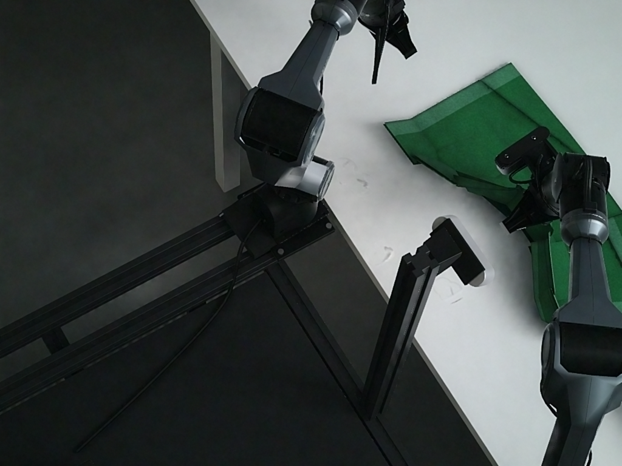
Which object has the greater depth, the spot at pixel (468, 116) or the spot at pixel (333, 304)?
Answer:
spot at pixel (333, 304)
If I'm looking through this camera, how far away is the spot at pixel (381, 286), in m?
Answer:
1.94
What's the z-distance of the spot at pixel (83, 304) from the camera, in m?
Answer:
1.91
